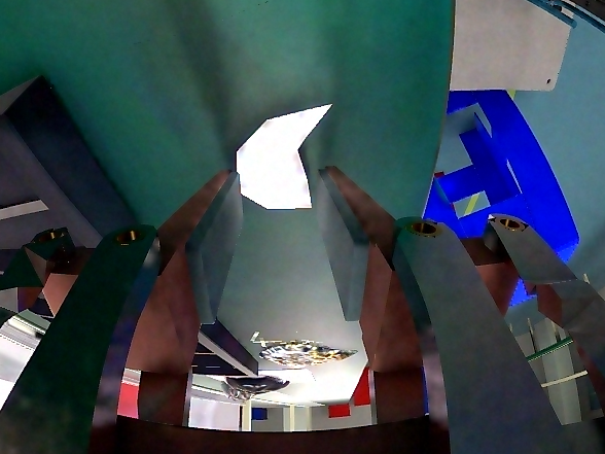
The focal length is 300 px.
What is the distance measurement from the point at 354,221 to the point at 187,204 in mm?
40

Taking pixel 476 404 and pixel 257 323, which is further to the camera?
pixel 257 323

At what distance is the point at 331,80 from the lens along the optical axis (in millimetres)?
90

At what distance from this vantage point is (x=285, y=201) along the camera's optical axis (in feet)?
0.397

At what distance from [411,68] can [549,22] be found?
51.1cm

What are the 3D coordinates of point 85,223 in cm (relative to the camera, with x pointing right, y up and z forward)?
(-8.6, 0.1, 9.9)

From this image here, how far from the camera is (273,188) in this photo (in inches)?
4.50

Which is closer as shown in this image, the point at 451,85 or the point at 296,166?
the point at 296,166

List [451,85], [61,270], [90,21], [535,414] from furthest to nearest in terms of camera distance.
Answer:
[451,85], [90,21], [61,270], [535,414]

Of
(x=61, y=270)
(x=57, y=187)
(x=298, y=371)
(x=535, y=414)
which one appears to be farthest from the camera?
(x=298, y=371)

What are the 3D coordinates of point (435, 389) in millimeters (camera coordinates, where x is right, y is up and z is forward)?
(11, -13, 21)

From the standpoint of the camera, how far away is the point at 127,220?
5.14 inches

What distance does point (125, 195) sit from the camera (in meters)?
0.126

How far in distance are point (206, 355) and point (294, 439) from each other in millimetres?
411

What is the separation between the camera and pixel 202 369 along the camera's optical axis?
450 millimetres

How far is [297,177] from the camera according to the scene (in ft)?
0.362

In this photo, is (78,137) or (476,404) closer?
(476,404)

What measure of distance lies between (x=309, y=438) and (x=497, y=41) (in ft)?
1.773

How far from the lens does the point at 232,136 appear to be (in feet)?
0.348

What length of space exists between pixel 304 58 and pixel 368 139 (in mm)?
42

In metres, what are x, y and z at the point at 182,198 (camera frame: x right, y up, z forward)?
(-0.055, 0.013, 0.132)

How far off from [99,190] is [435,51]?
13.9 cm

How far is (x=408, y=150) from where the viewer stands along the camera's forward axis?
117mm
